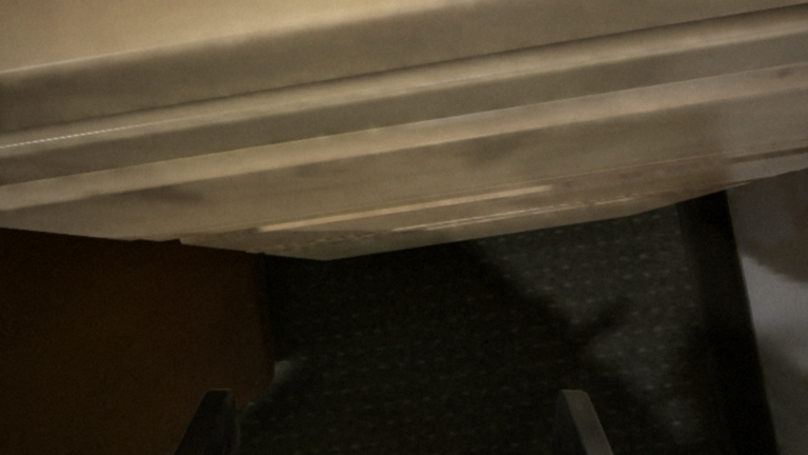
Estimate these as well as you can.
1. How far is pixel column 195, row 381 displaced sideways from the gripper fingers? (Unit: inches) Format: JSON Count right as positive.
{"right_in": -6.9}
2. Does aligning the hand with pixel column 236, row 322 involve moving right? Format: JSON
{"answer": false}
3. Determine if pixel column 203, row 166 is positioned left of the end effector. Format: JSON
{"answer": true}
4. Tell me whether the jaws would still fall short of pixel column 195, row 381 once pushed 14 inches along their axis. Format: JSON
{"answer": false}
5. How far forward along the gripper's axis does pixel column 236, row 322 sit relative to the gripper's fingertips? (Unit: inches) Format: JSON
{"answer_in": 14.1}
